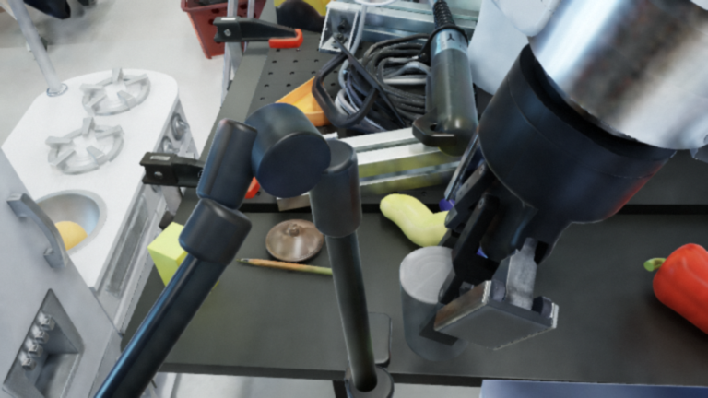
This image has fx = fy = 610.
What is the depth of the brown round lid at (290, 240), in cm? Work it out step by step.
Actual size ≈ 5.0 cm
Edges: (265, 240), (323, 240)
Size in the image = 323 − 265 = 58 px
Depth = focal length × actual size / size in the image = 610 × 5.0 / 58 = 52.6 cm
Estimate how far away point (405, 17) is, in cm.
69.6
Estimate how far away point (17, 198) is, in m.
0.69
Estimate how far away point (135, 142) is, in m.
1.10
